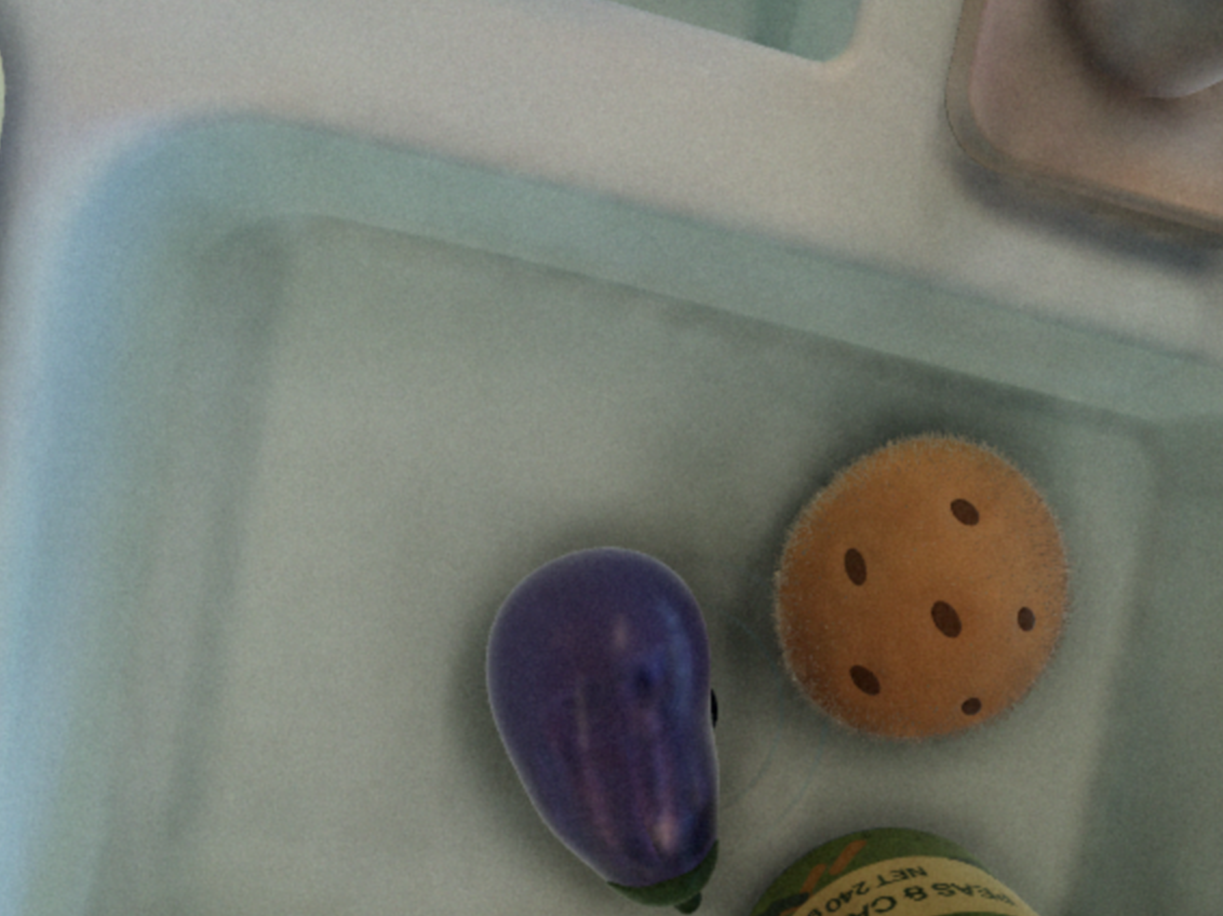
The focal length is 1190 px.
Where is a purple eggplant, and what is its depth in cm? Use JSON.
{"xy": [612, 722], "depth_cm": 19.2}
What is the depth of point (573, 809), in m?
0.20
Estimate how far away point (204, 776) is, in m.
0.22
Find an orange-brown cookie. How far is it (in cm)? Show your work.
Position in the image: (919, 539)
Edges: (778, 643), (1067, 538)
Span in the image = sqrt((1067 - 778)^2 + (643 - 538)^2) = 307 px
Real span: about 5.7 cm
Depth = focal length * real span / span in the image = 1190 * 5.7 / 307 = 22.1 cm
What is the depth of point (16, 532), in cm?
15.3
